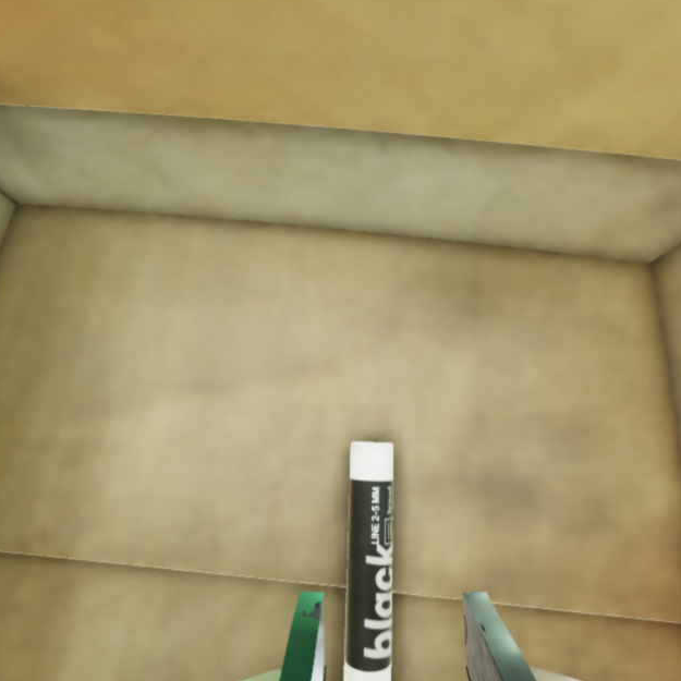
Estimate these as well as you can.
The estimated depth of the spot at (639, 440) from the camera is 174 millimetres.
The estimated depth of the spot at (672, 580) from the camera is 160 millimetres.
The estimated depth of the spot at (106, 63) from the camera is 111 millimetres.
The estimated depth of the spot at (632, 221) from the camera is 166 millimetres.
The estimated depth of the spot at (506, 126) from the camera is 115 millimetres.
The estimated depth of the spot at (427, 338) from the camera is 187 millimetres.
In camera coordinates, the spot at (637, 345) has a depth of 184 millimetres.
